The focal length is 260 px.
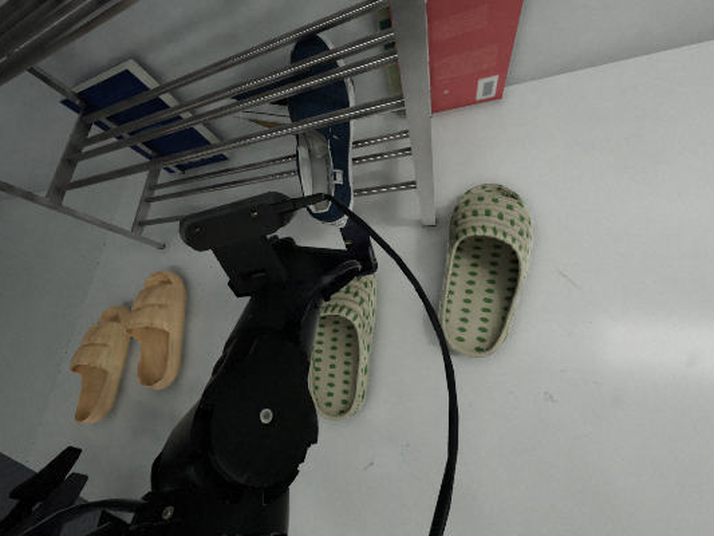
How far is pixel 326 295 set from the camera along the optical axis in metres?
0.21

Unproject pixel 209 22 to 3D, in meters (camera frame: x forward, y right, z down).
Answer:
(0.385, -0.227, -0.377)

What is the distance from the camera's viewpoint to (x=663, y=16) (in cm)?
35.9

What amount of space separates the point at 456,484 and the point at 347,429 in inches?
5.92

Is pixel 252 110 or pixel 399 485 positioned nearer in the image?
pixel 399 485

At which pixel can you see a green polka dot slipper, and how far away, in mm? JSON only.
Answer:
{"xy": [485, 315], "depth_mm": 351}

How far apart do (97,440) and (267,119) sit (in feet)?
2.43

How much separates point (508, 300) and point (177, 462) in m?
0.36

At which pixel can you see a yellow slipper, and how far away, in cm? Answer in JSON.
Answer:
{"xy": [149, 318], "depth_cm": 48.6}

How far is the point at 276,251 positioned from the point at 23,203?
4.959 feet

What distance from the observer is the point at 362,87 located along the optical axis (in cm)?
47.6

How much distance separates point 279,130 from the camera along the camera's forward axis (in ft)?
0.95

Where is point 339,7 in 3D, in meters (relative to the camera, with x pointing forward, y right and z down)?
(0.362, -0.025, -0.367)

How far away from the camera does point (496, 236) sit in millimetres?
314

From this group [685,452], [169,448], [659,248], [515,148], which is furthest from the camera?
[515,148]

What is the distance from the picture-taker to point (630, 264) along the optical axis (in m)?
0.34

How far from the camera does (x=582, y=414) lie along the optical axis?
311 mm

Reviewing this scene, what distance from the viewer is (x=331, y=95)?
0.34 metres

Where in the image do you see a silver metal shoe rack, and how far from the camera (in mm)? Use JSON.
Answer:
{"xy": [7, 24], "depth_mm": 276}

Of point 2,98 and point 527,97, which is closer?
point 527,97
